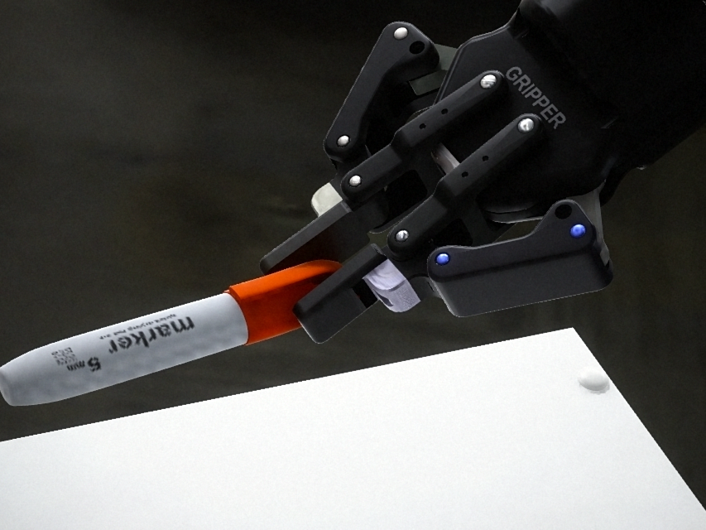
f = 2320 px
Prompt: Is point [304, 457] or point [213, 18] the nearer one?
Response: point [304, 457]

Prompt: Which is the far one, point [209, 515] or point [684, 146]?
Response: Point [684, 146] is the more distant one.

Prompt: Looking at this photo, what's the depth of point [290, 221]?
Response: Looks like 6.6 feet.

Prompt: Can you tell me which is farther away, point [681, 468] or point [489, 200]?
Response: My answer is point [681, 468].

Prompt: If I drew a straight line from point [290, 221] to point [304, 457], how long would it be?
Response: It comes to 3.6 feet.

Prompt: Any idea how far point [213, 18] is from point [684, 146]?
Response: Around 1.5 feet, point to point.

